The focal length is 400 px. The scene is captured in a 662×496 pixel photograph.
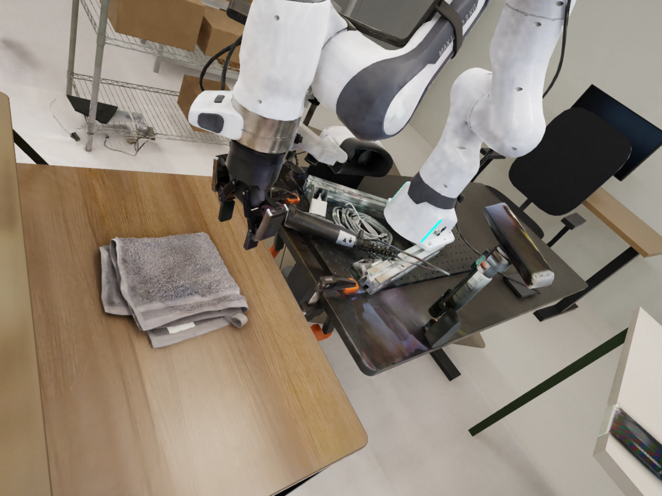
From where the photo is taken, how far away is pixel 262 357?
0.62m

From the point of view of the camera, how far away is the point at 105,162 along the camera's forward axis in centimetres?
179.8

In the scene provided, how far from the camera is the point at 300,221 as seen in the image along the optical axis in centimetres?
84.4

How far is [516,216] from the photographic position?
1.68m

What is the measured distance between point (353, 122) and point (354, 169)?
58.0cm

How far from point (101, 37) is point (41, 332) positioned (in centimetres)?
142.0

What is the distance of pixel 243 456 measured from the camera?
50.9cm

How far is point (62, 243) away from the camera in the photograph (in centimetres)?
60.4

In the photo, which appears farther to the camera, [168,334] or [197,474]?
[168,334]

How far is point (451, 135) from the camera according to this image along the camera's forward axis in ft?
2.87

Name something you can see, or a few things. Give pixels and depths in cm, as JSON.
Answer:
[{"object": "grey towel", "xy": [161, 286], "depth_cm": 60.2}]

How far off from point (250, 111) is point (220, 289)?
12.31 inches

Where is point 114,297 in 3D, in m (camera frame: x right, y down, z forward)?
(-0.312, 0.072, 0.573)

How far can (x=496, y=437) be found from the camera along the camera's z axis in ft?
5.64

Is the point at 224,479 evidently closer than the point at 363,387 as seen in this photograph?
Yes

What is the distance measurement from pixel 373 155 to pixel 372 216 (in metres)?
0.16

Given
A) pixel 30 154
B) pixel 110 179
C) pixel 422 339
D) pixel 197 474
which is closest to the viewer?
pixel 197 474

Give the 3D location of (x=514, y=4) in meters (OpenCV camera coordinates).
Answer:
(0.314, -0.416, 0.680)
